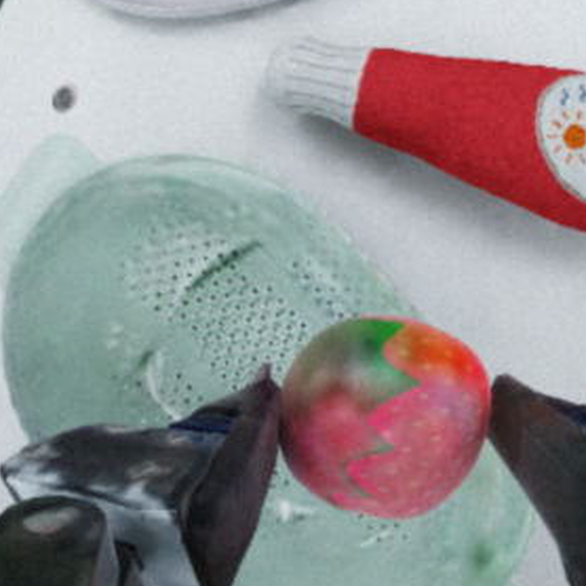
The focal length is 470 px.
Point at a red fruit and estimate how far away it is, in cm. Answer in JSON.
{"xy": [355, 452], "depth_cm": 8.3}
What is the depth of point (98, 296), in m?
0.23
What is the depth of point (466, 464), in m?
0.10
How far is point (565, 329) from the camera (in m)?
0.26
